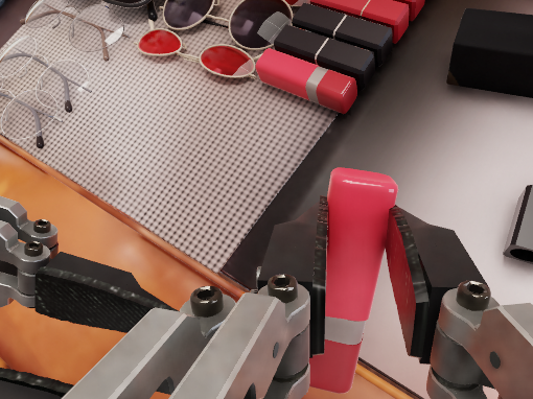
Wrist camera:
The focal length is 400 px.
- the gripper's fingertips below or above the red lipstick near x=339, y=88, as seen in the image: below
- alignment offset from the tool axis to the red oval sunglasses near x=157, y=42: left 0.159 metres, up 0.048 metres
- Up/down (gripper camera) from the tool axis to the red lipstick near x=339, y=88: up
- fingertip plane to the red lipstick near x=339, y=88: 0.158 metres
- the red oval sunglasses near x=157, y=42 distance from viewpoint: 0.340 metres
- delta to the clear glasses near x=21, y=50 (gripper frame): left 0.302 metres, up 0.041 metres, forward 0.271 metres
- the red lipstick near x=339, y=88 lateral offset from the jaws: left 0.004 metres
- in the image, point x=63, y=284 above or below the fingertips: below
